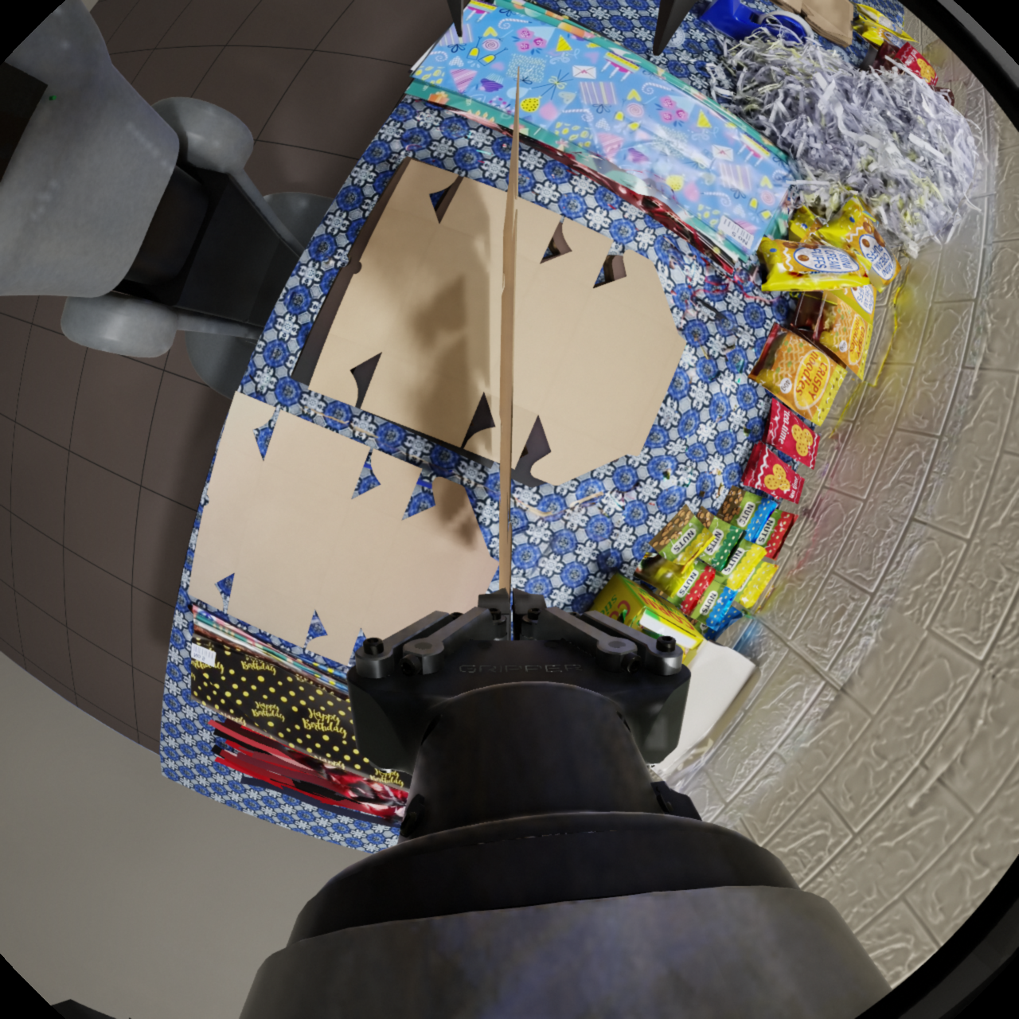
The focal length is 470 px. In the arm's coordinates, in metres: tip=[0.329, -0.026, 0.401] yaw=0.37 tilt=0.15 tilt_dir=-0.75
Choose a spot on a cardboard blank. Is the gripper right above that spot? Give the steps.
Cardboard blank: at (411, 279)
Where the gripper would land: (480, 466)
Error right in the picture: about -0.086 m
Error up in the picture: about 0.233 m
Picture right, in the arm's axes = (cos(yaw), sin(yaw)) = (cos(0.37), sin(0.37)) = (0.932, 0.362)
Picture up, in the arm's axes = (-sin(yaw), cos(yaw)) = (-0.362, 0.932)
Move = error right * picture right + error up * picture up = -0.086 * (0.932, 0.362) + 0.233 * (-0.362, 0.932) = (-0.164, 0.186) m
New position = tip + move = (0.329, -0.026) + (-0.164, 0.186) = (0.165, 0.160) m
Distance to move = sqrt((-0.164)^2 + 0.186^2) = 0.248 m
Lined up (within 0.02 m)? 0.248 >= 0.02, so no
